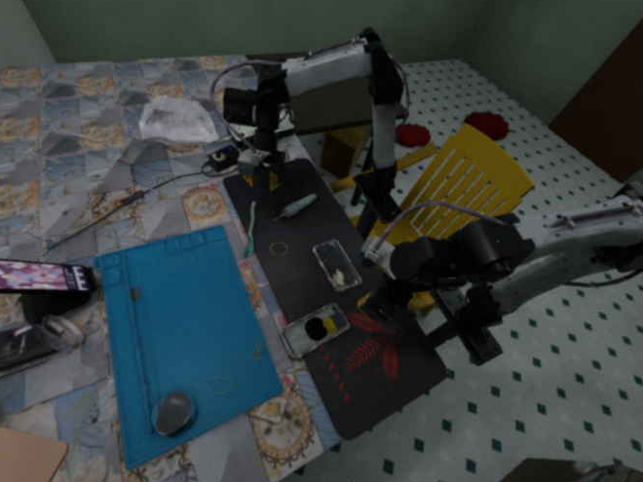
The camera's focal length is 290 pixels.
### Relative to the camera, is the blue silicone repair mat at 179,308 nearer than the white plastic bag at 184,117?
yes

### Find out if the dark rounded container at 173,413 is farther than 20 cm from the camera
yes

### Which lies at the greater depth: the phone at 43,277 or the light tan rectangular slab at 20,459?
the phone

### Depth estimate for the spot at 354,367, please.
65 cm

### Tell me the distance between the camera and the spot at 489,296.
62 cm

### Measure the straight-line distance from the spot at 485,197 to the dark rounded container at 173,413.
112 cm

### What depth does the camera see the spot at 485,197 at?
105 cm

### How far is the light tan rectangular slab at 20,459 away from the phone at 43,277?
31 cm

